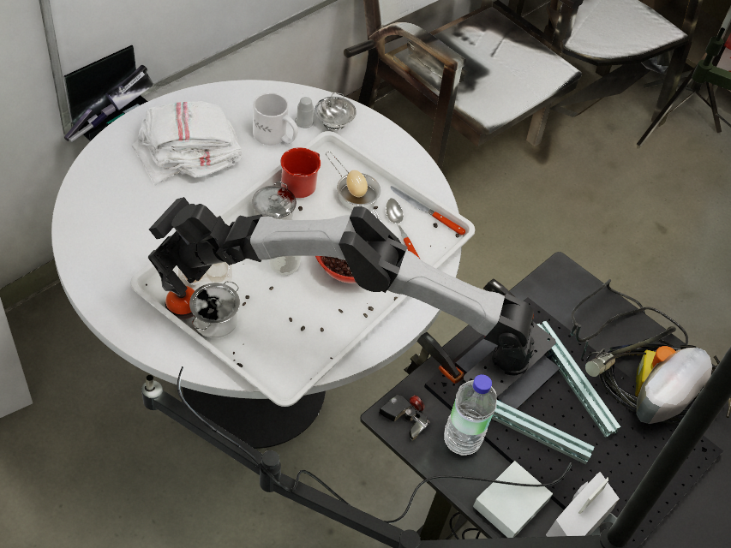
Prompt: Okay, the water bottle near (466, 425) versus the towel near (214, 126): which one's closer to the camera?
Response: The water bottle.

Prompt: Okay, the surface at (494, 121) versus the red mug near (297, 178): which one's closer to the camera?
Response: The red mug near (297, 178).

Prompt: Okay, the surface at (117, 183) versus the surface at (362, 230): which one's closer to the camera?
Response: The surface at (362, 230).

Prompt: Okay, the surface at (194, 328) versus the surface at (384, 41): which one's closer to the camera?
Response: The surface at (194, 328).

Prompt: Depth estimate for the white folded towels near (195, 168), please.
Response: Approximately 2.28 meters.

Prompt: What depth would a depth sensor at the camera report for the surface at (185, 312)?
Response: Approximately 2.03 meters.

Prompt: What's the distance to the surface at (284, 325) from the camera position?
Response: Approximately 2.07 meters.

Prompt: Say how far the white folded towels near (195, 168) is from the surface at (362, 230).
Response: Approximately 0.68 meters.

